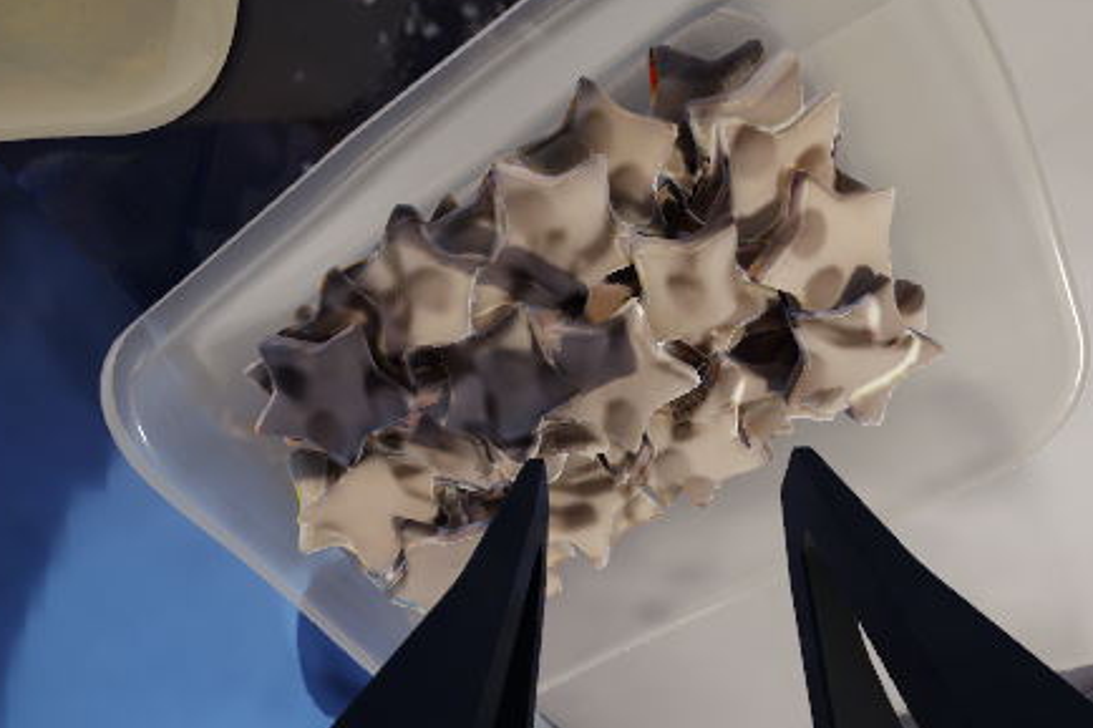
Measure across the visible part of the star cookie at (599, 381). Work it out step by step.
Real size ≈ 3.1 cm
Edge pixels: (550, 420), (654, 339)
Size in the image = sqrt((654 - 550)^2 + (420 - 339)^2) = 132 px
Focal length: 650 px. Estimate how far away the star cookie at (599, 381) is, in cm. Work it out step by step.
Depth = focal length * real size / size in the image = 650 * 3.1 / 132 = 15.3 cm
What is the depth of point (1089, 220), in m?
0.166
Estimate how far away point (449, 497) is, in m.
0.185
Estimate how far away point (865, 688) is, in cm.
10.3
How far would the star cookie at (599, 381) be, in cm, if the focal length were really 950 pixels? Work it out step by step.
Depth = focal length * real size / size in the image = 950 * 3.1 / 132 = 22.3 cm
